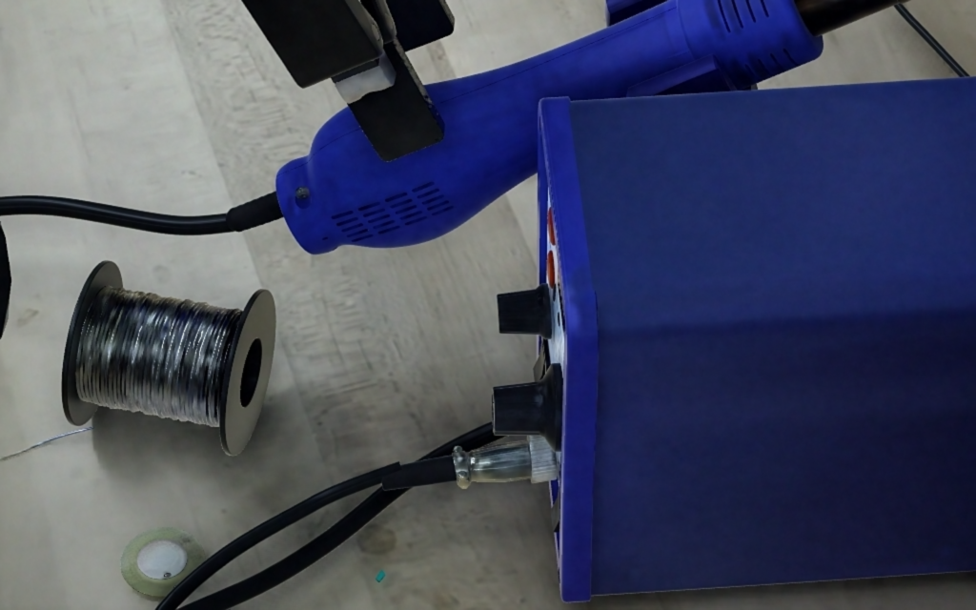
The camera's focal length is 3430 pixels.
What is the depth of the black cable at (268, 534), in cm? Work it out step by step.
Real size ≈ 8.0 cm
Edge pixels: (162, 600), (378, 468)
Size in pixels = √((378 − 162)² + (600 − 468)²) = 253 px
Depth = focal length × real size / size in pixels = 3430 × 8.0 / 253 = 108.5 cm
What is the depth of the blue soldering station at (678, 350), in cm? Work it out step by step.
Real size ≈ 16.3 cm
Edge pixels: (678, 67), (678, 590)
Size in pixels = 590 − 67 = 523 px
Depth = focal length × real size / size in pixels = 3430 × 16.3 / 523 = 106.9 cm
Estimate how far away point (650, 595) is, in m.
1.087
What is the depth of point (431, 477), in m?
1.080
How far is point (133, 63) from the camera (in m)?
1.244
